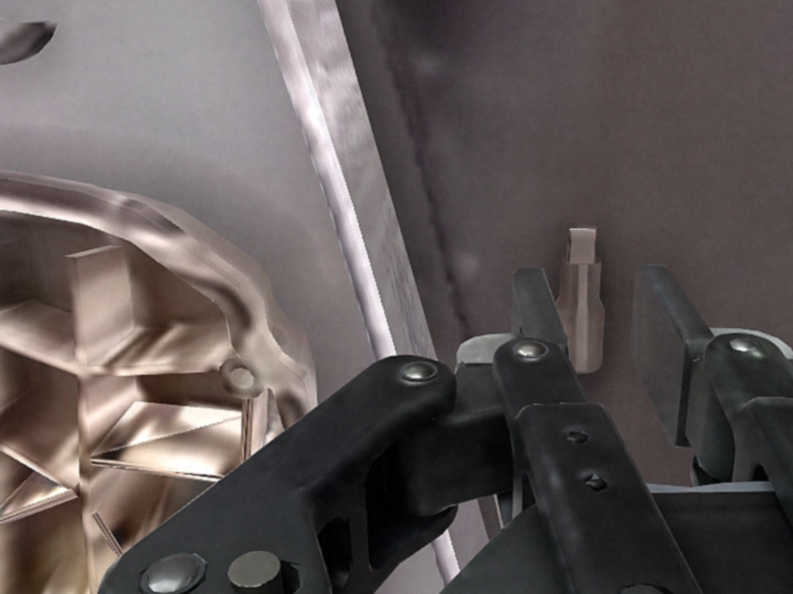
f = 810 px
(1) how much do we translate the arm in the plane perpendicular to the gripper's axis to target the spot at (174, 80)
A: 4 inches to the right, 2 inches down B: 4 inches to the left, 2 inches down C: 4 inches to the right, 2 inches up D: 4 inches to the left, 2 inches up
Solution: D
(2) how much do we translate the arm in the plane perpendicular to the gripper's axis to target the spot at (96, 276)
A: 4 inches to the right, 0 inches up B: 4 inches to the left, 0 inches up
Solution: B
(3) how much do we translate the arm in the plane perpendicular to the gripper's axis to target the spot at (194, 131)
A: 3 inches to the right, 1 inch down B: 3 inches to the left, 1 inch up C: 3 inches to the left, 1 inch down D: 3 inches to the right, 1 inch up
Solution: B
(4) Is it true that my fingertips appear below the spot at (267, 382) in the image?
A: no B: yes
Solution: A
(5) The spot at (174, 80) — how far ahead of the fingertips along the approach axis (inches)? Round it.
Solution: 1 inch
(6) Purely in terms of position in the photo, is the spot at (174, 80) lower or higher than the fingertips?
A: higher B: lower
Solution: A
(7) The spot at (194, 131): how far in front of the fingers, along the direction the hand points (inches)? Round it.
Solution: 1 inch
